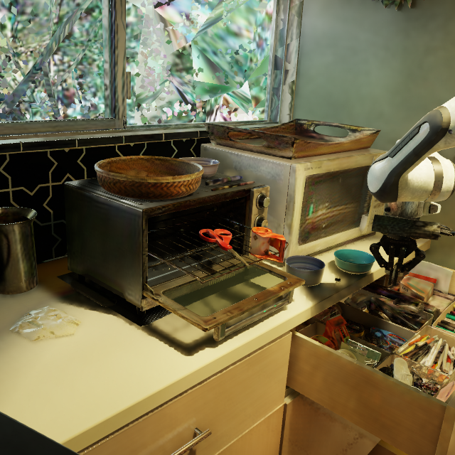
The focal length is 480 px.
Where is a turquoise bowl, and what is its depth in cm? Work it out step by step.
Location: (350, 263)
Edges: (334, 257), (372, 265)
Size in pixels = √((372 - 334)² + (265 - 257)²) = 39 px
Physical size ≈ 10.5 cm
Depth = focal length · physical size / size in pixels = 480 · 10.5 / 39 = 129.2 cm
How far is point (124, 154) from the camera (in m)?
1.431
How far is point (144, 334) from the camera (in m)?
0.999
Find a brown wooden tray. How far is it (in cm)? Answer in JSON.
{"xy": [296, 143], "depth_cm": 130.6}
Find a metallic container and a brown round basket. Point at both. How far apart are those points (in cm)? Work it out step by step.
Metallic container: at (7, 252), depth ≈ 109.7 cm
Brown round basket: at (130, 174), depth ≈ 120.2 cm
Difference across the image ≈ 32.4 cm
Depth difference = 120.2 - 109.7 = 10.5 cm
Straight-line distance = √(difference across the image² + depth difference²) = √(32.4² + 10.5²) = 34.1 cm
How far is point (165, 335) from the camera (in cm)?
99.8
